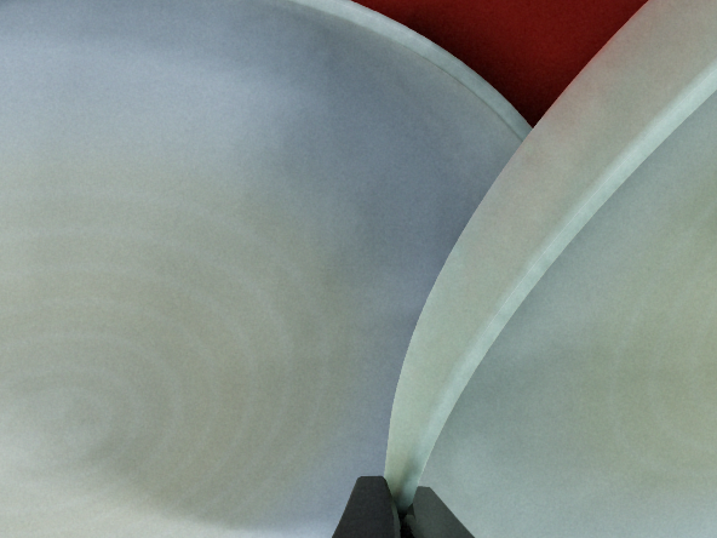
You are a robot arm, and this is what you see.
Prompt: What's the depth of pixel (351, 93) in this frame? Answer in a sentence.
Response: The camera depth at pixel (351, 93) is 0.145 m.

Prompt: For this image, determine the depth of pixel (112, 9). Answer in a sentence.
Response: Along the camera's viewing axis, pixel (112, 9) is 0.123 m out.

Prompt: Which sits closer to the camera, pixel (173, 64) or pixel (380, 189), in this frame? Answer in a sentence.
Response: Measured from the camera, the closer of pixel (173, 64) and pixel (380, 189) is pixel (173, 64).

